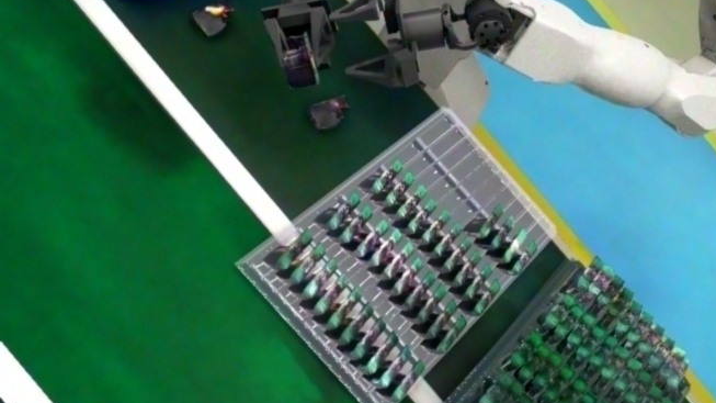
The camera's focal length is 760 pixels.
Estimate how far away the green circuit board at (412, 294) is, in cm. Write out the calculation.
True size ≈ 8.0 cm
Edge pixels: (393, 307), (434, 281)
Size in the image = √((434 − 393)² + (307 − 281)²) = 49 px
Depth = focal length × true size ÷ size in the image = 760 × 8.0 ÷ 49 = 124.1 cm
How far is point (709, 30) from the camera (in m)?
1.234
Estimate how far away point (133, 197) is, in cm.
113.7
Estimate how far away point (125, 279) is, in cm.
108.7
